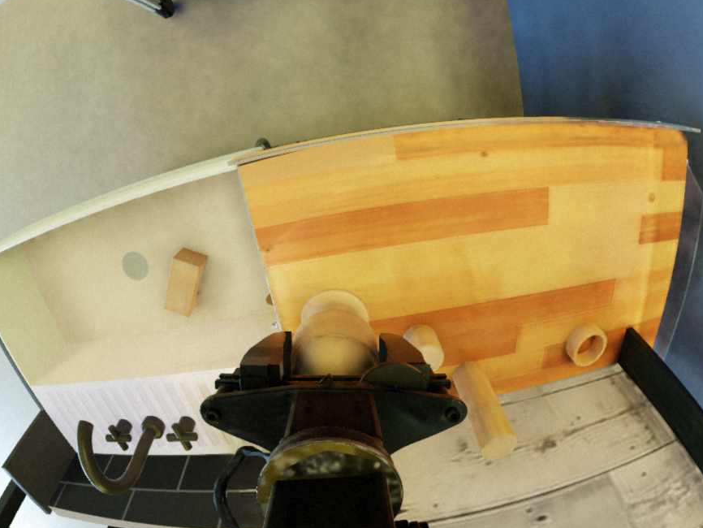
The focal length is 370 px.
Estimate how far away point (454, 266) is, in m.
0.273
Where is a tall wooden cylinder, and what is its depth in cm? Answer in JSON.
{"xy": [495, 443], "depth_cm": 24.0}
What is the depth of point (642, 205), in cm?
24.3
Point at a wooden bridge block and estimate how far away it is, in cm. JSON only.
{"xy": [188, 266], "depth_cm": 33.8}
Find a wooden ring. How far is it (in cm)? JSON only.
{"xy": [586, 359], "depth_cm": 30.6}
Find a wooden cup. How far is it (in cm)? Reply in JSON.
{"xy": [327, 321], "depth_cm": 18.6}
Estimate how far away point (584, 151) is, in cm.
22.6
